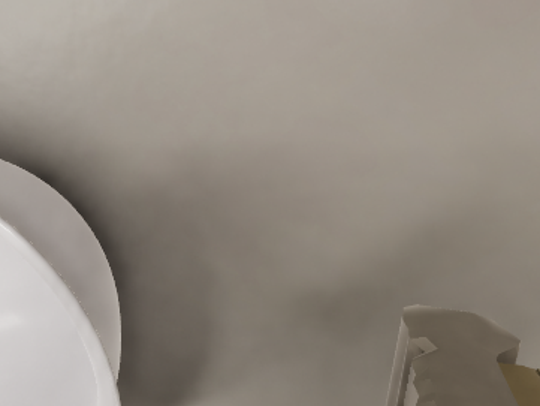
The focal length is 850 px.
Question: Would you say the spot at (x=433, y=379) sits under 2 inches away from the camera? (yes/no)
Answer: No.

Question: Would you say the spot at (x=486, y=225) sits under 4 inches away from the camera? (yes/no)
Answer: No.

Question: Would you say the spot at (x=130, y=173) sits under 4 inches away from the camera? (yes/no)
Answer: No.

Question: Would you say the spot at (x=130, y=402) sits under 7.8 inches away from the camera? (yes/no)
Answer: No.

